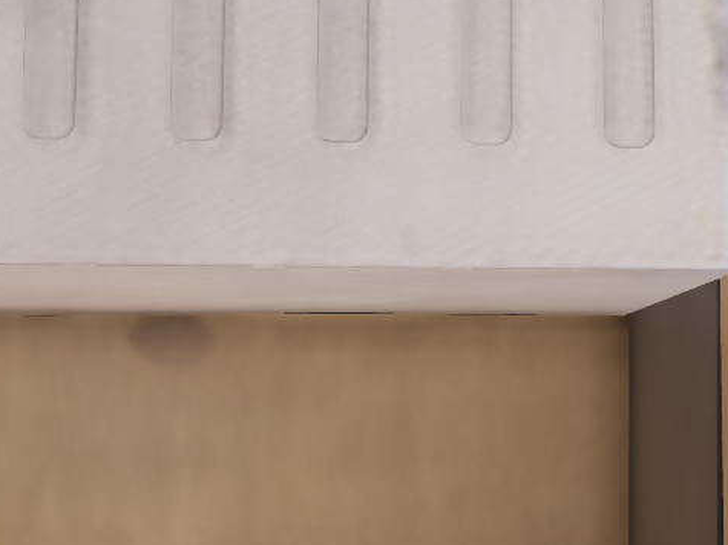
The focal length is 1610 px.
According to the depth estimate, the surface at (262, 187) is 8.1 inches from the camera.
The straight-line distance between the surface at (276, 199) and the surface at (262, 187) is 0.1 inches.
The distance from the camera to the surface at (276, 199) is 8.1 inches.
